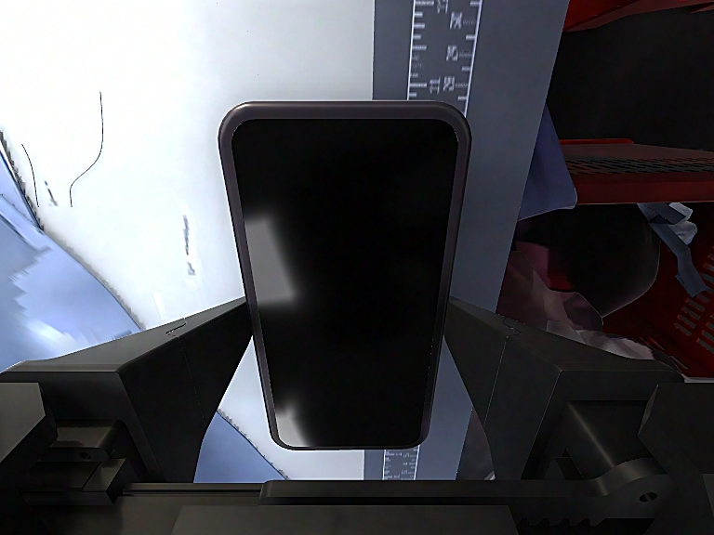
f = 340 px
From the lens, the fabric strip near (689, 273) is about 0.647 metres away.
The image puts the blue fabric panel near (8, 176) at a depth of 0.142 metres.
In camera coordinates, the mobile phone near (330, 342) has a depth of 0.141 metres.
